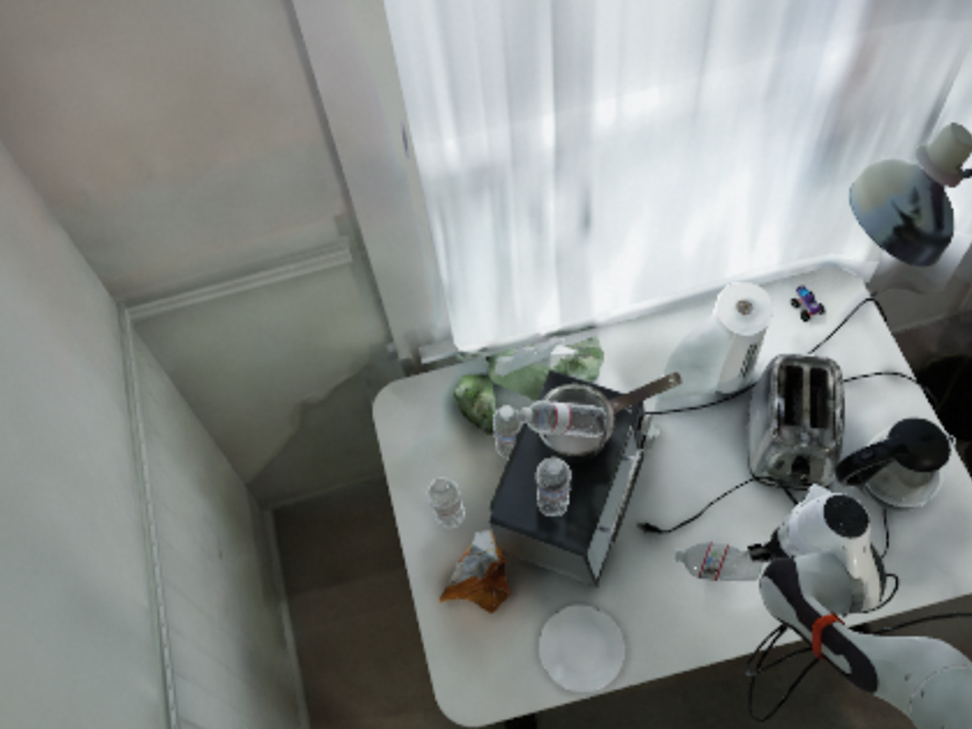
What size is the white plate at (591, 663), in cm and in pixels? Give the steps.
True size ≈ 16.4 cm
Edge pixels: (582, 606), (582, 691)
Size in the image = 691 − 606 = 85 px
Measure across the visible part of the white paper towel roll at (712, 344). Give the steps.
True size ≈ 15.5 cm
Edge pixels: (686, 335), (756, 359)
Size in the image = √((756 − 686)² + (359 − 335)²) = 74 px
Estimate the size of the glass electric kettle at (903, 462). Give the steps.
True size ≈ 16.1 cm
Edge pixels: (867, 444), (941, 481)
Size in the image = √((941 − 867)² + (481 − 444)²) = 83 px
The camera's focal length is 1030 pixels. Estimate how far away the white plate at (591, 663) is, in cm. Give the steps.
Distance = focal length × true size / size in the image = 1030 × 16.4 / 85 = 198.7 cm
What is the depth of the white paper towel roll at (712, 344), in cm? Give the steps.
Distance = focal length × true size / size in the image = 1030 × 15.5 / 74 = 215.7 cm
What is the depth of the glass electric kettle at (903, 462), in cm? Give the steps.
Distance = focal length × true size / size in the image = 1030 × 16.1 / 83 = 199.8 cm
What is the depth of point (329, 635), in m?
2.903
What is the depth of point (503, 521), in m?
2.027
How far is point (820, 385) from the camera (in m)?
2.167
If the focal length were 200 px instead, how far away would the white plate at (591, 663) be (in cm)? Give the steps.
Distance = focal length × true size / size in the image = 200 × 16.4 / 85 = 38.6 cm
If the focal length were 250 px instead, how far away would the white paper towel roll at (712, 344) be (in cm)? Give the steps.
Distance = focal length × true size / size in the image = 250 × 15.5 / 74 = 52.4 cm
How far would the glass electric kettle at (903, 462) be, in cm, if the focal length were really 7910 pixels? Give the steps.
Distance = focal length × true size / size in the image = 7910 × 16.1 / 83 = 1534.3 cm
